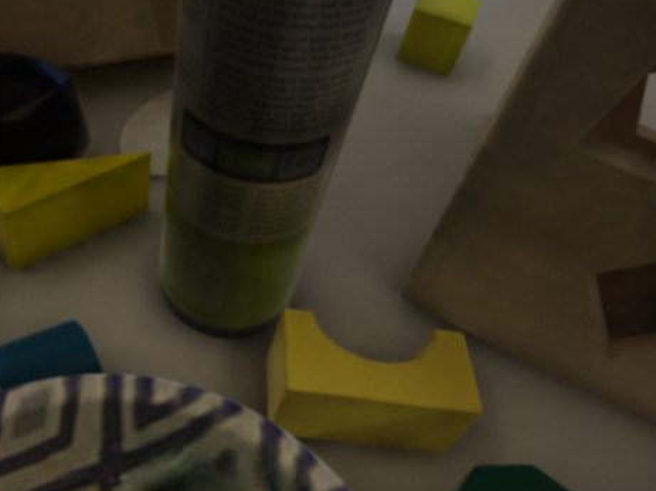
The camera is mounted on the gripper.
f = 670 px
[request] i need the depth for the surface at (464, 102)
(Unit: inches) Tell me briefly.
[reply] I'd say 15 inches.
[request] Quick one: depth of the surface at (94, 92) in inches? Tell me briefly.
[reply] Somewhere near 12 inches.
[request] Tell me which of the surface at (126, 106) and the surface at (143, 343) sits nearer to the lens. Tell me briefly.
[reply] That would be the surface at (143, 343).
